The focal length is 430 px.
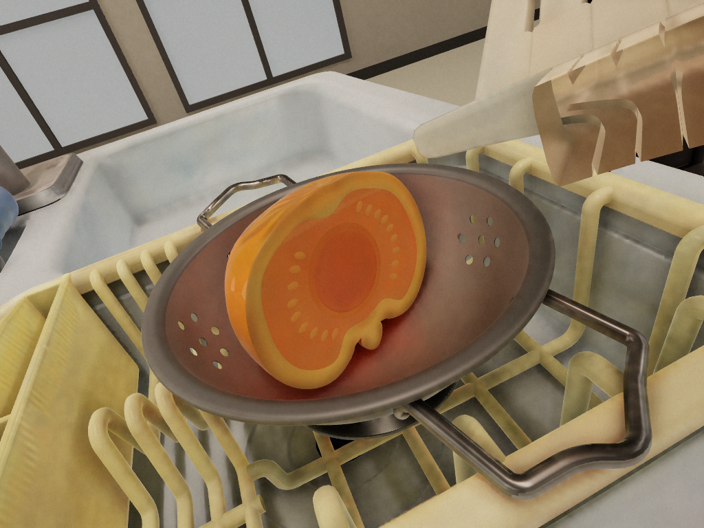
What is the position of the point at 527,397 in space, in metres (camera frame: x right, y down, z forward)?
(0.056, 0.042, 0.136)

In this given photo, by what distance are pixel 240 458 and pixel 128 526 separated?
51 mm

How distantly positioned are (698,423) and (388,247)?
0.07 metres

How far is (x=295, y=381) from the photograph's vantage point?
102mm

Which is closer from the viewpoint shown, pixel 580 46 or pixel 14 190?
pixel 580 46

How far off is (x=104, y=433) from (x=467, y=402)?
0.10 metres

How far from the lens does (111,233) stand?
27.9 cm

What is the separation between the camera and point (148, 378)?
168 millimetres

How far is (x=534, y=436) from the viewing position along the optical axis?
12.6cm

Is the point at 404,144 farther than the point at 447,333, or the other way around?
the point at 404,144

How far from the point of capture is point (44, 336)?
0.12 m

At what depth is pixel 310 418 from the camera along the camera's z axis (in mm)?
69

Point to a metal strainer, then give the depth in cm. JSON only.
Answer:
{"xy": [476, 311], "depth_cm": 11.4}

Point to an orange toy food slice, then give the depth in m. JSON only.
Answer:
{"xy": [365, 249], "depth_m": 0.113}

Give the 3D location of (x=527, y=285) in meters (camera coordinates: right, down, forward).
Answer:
(0.034, 0.004, 0.082)

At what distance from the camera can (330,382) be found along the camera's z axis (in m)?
0.11

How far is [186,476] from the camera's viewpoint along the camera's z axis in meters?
0.14

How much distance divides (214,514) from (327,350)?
0.05 meters

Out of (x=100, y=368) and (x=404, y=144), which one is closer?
(x=100, y=368)
